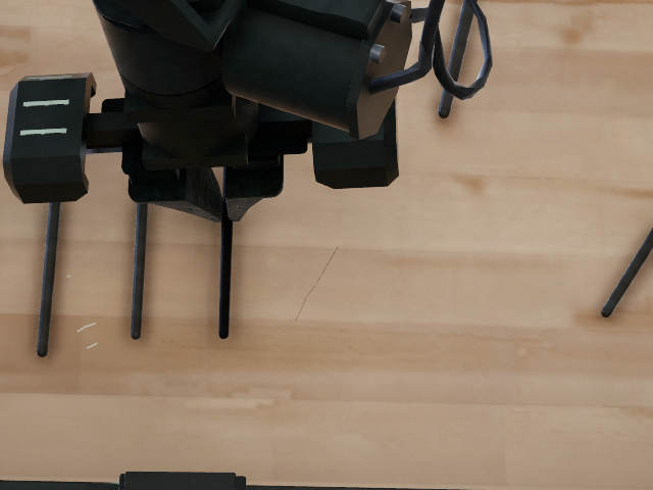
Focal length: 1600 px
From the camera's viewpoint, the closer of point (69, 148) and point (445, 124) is point (69, 148).
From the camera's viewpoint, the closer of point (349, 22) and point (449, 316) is point (349, 22).
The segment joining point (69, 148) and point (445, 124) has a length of 24 centimeters.
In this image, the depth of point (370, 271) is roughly 85 centimeters.
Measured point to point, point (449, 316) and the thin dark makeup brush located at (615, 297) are 9 centimeters apart.
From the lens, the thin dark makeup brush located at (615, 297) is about 84 centimeters away.
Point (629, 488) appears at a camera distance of 80 centimeters.
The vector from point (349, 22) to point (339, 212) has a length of 25 centimeters.
